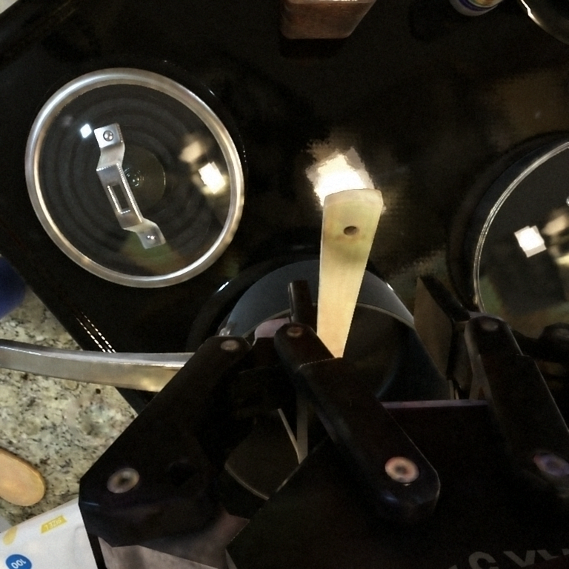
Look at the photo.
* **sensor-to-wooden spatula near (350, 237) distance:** 216 mm
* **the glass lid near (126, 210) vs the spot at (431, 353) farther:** the glass lid near (126, 210)
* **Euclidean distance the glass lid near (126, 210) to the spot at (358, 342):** 234 mm
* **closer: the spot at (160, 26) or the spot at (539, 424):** the spot at (539, 424)
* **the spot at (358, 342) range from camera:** 417 mm
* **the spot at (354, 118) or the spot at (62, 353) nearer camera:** the spot at (62, 353)
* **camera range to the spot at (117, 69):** 332 mm
